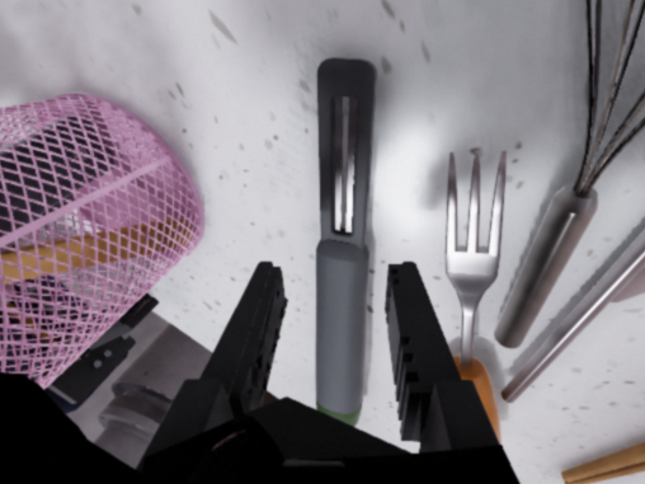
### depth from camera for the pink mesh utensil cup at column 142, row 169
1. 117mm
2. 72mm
1

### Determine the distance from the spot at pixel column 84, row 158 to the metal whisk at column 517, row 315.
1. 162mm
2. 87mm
1

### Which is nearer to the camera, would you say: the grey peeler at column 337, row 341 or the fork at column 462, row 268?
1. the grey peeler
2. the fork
2

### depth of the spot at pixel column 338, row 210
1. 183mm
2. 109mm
2

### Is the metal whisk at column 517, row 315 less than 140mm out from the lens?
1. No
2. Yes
2

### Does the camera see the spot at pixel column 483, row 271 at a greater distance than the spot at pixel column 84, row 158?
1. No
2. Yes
1

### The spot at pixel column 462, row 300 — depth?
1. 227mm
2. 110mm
2

